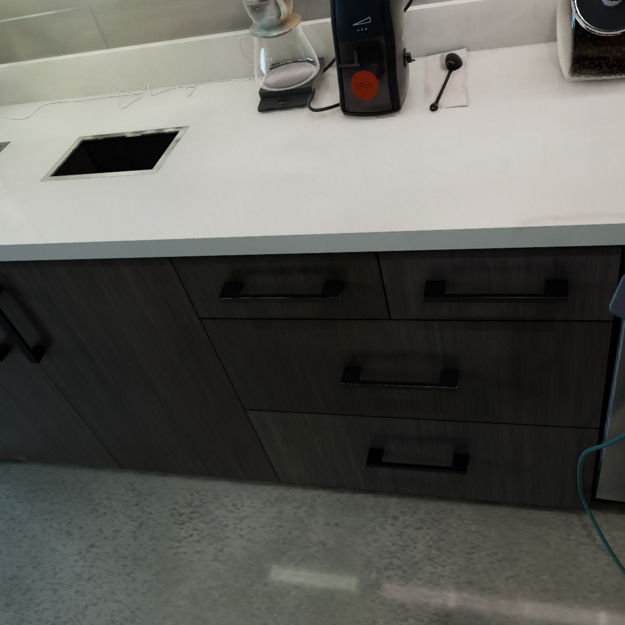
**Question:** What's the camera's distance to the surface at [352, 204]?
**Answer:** 106 centimeters

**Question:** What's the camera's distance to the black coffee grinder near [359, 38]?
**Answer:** 115 centimeters

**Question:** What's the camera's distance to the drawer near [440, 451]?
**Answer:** 141 centimeters

